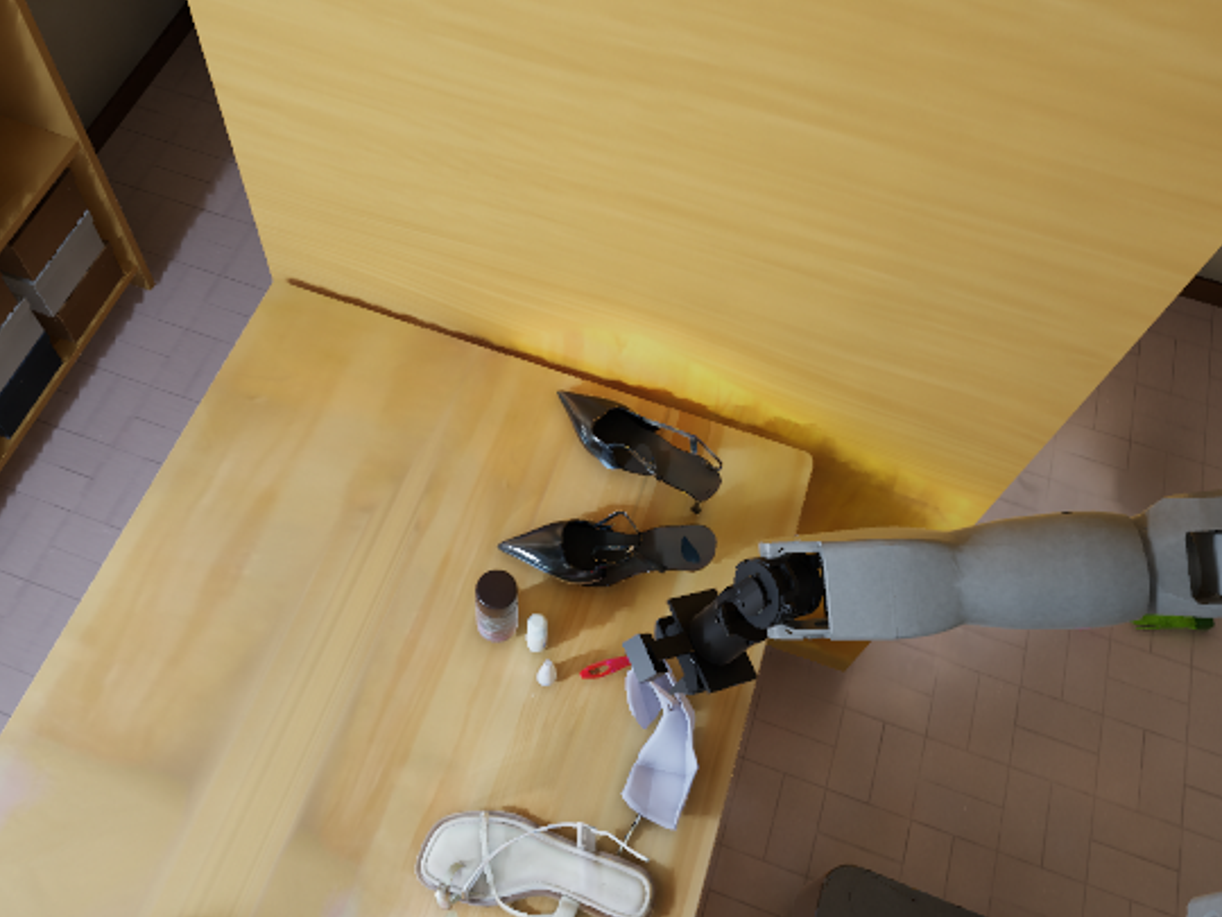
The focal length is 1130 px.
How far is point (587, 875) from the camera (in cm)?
122.2
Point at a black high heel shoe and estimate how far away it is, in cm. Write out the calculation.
Pixel: (609, 553)
Endpoints: (523, 563), (712, 531)
Span in pixels = sqrt((712 - 523)**2 + (563 - 531)**2) = 192 px
Physical span ~ 23.7 cm
Depth = focal length * physical span / span in pixels = 1130 * 23.7 / 192 = 139.5 cm
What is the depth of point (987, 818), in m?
2.030
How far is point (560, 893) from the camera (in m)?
1.218
